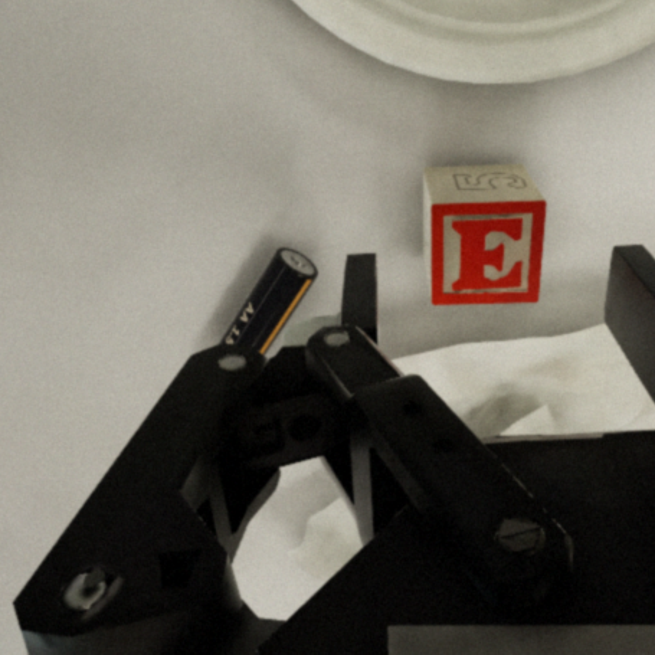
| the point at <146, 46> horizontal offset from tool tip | Left: 89 mm. |
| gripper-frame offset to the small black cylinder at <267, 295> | Left: 61 mm, then down: 18 mm, then forward: 26 mm. |
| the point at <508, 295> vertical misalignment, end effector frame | Down: 10 mm. |
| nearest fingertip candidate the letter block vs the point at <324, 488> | The letter block. |
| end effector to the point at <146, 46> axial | 41 mm. |
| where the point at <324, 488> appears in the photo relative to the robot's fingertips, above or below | Below. |
